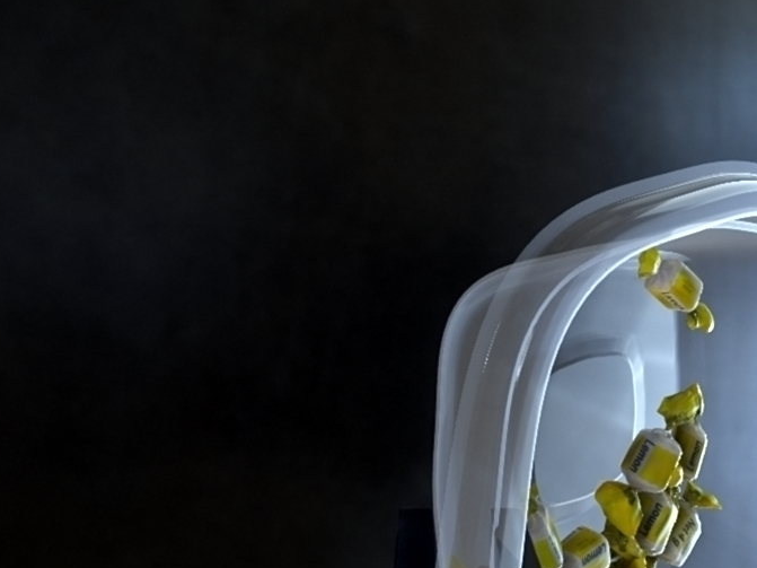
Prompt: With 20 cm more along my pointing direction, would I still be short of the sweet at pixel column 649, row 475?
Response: No

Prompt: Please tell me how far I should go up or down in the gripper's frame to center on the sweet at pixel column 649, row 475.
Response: Down by 1.6 cm

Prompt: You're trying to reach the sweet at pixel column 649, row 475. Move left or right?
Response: right

